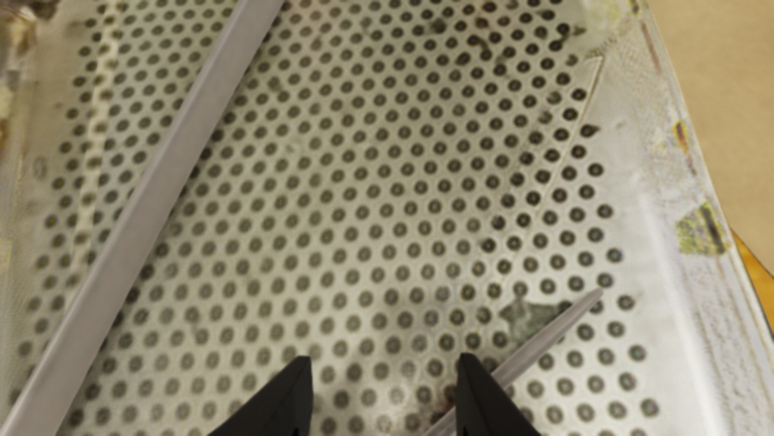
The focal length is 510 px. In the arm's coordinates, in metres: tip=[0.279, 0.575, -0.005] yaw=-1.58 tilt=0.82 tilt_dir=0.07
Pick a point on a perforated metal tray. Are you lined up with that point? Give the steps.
Perforated metal tray: pixel (84, 231)
Spot straight below the gripper: (407, 388)
Offset right in the picture ≈ -0.141 m
Offset up in the picture ≈ 0.058 m
Picture right, in the arm's axes = (cos(yaw), sin(yaw)) = (cos(-1.58), sin(-1.58)) = (-0.009, -1.000)
Picture up, in the arm's axes = (-sin(yaw), cos(yaw)) = (1.000, -0.009)
Move = offset right × picture right + offset up × picture up = -0.141 × (-0.009, -1.000) + 0.058 × (1.000, -0.009) = (0.059, 0.140) m
Target = tip + move = (0.279, 0.575) + (0.059, 0.140) = (0.338, 0.715) m
Length of the move = √(0.059² + 0.140²) = 0.152 m
Lined up (within 0.02 m)? 0.152 ≥ 0.02, so no
